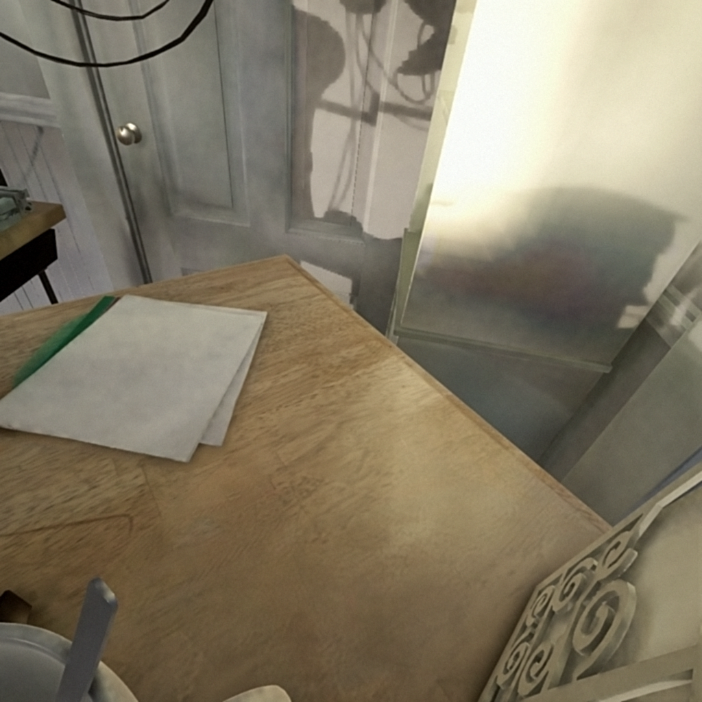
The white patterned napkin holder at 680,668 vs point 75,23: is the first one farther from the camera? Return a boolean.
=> false
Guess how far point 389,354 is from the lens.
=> roughly 36.5 centimeters
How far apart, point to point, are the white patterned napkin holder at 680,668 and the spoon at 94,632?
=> roughly 12.0 centimeters
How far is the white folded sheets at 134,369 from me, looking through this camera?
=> roughly 30.8 centimeters
